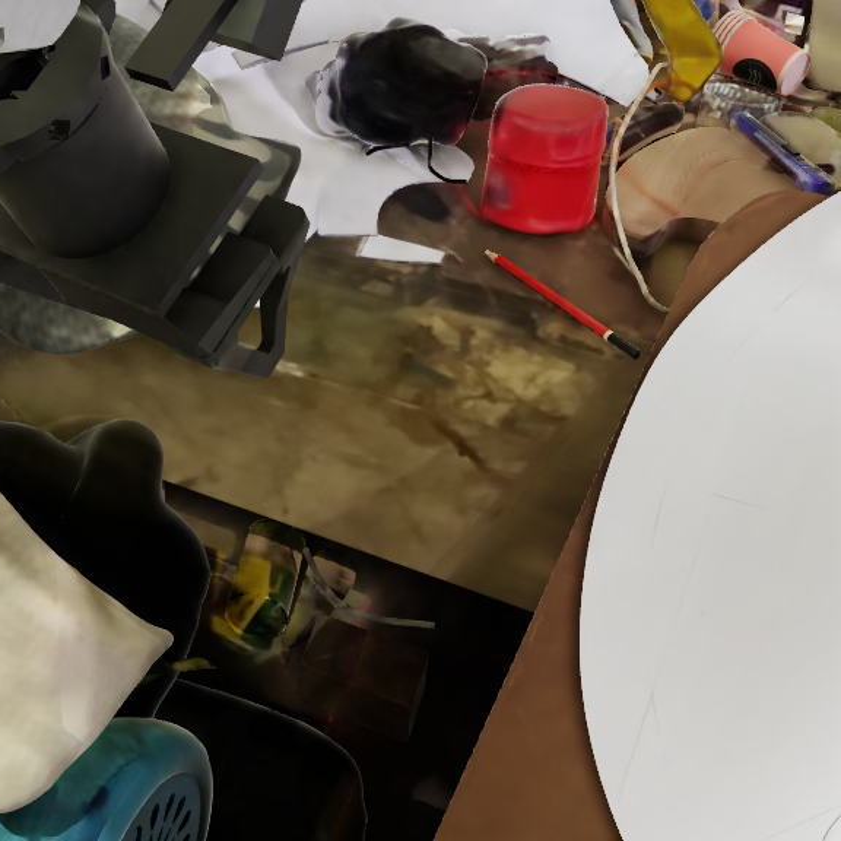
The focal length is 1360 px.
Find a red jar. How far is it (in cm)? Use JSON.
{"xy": [539, 197], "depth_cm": 94.5}
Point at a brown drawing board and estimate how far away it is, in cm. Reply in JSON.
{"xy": [524, 783], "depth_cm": 77.3}
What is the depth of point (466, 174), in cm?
102.1
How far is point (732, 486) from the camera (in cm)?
79.2
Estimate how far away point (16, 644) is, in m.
0.79
